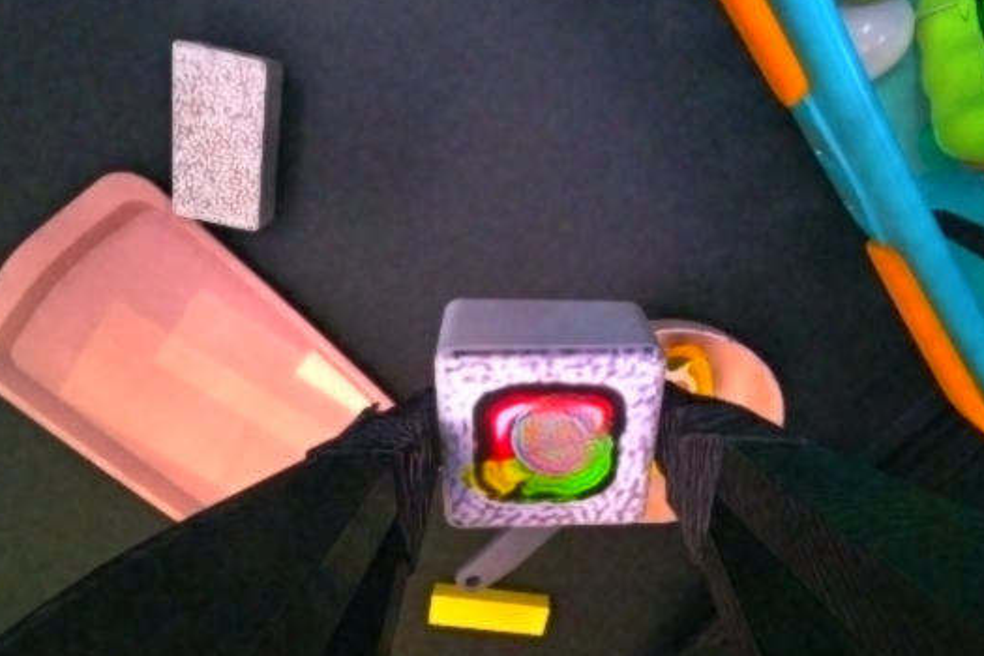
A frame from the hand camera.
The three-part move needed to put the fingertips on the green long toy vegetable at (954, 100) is 6 inches to the right, 1 inch up and 6 inches forward.
